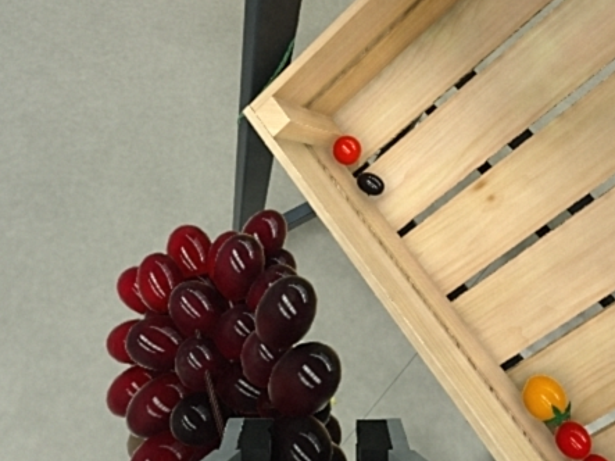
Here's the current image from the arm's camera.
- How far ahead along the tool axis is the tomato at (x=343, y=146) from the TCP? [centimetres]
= 31.7
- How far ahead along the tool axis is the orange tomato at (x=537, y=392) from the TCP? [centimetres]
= 22.1
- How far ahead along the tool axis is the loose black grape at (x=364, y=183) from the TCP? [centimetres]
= 31.3
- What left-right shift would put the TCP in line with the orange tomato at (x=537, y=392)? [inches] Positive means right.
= 7.1
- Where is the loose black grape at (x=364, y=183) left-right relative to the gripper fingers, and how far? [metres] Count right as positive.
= 0.046
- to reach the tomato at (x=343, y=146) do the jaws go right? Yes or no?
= Yes.
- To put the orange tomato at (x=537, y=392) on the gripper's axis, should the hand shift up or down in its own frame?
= down
